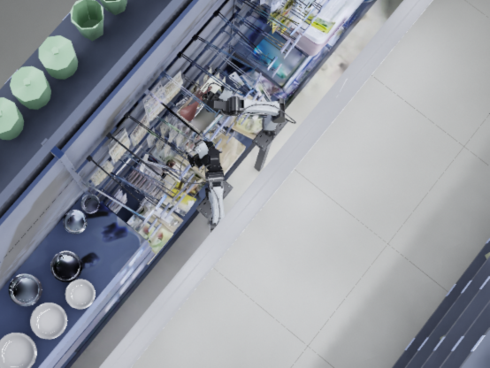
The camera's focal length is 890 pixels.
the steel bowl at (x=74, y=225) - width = 12 centimeters
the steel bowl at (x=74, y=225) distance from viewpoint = 458 centimeters
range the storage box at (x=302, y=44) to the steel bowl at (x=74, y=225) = 170 centimeters
